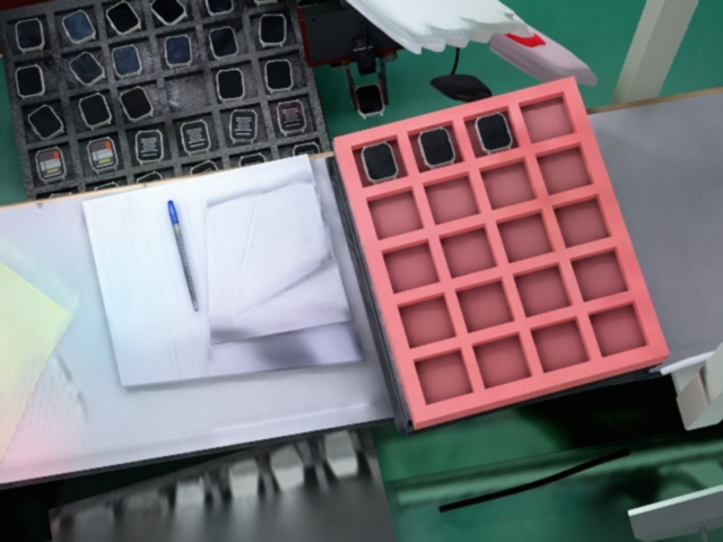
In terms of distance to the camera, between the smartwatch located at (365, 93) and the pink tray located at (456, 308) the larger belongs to the smartwatch.
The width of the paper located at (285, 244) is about 0.16 meters.
